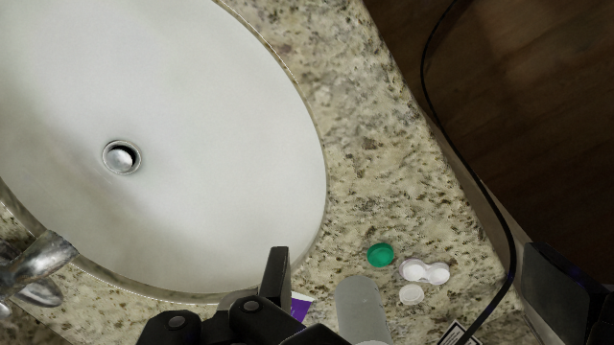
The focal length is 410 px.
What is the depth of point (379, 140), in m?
0.435
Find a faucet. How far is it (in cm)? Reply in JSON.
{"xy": [29, 272], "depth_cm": 40.2}
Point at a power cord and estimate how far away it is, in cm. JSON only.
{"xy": [426, 96], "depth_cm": 103.9}
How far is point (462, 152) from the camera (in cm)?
138.1
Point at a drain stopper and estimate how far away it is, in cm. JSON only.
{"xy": [118, 159], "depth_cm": 59.4}
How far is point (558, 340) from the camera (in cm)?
51.4
